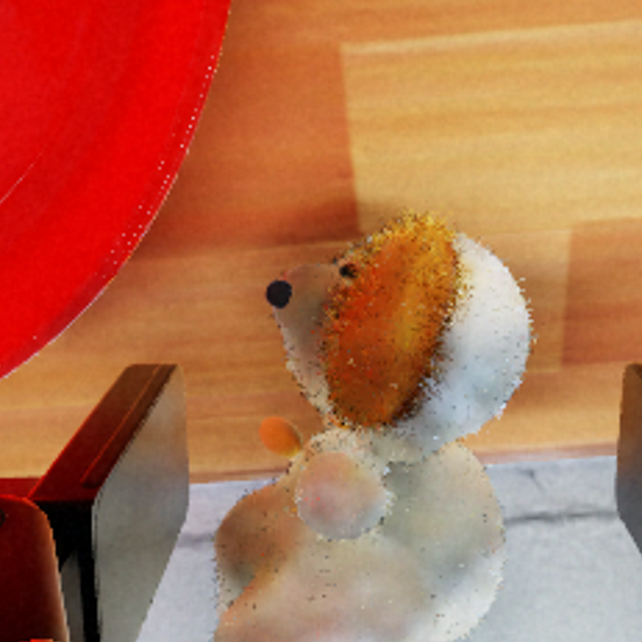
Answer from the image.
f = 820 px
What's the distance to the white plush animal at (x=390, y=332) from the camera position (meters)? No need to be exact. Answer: 0.09
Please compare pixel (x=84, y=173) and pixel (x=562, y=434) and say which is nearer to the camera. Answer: pixel (x=84, y=173)
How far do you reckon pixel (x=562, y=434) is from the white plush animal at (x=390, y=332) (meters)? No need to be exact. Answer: 0.07
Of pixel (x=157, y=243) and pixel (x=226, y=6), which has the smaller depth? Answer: pixel (x=226, y=6)
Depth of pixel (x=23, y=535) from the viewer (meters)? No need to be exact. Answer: 0.06
